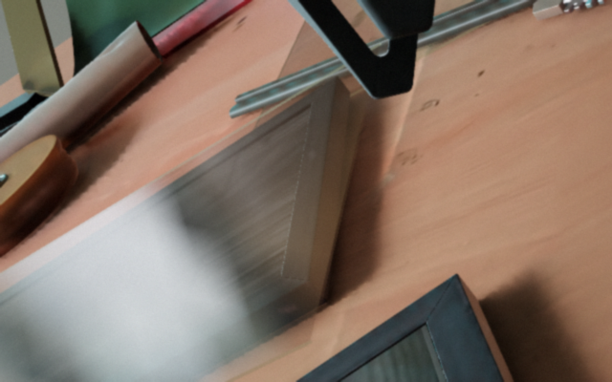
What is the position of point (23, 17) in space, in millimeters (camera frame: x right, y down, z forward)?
(-388, -238, 1565)

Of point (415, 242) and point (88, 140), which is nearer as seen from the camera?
point (415, 242)

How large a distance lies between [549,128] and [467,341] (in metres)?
0.171

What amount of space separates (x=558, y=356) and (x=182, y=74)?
79.5 cm

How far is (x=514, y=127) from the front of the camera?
59.8 cm

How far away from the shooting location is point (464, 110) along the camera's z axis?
656mm

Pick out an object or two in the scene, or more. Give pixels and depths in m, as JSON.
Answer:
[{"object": "flat olive strip", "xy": [32, 71], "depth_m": 1.493}, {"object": "beige cardboard roll", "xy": [98, 86], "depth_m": 1.215}]

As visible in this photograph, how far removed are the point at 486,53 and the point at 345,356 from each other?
27.8cm

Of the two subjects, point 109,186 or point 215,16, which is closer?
point 109,186

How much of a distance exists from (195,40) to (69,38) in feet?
2.248

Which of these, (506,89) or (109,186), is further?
(109,186)

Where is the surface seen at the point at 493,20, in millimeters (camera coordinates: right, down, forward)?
(121, -110, 736)

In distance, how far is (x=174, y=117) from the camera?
1.054 meters

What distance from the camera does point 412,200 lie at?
0.608m

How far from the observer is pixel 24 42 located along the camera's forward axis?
1534 millimetres

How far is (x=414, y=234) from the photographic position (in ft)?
1.889

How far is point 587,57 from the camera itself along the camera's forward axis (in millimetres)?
608

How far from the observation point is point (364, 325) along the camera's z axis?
536 millimetres
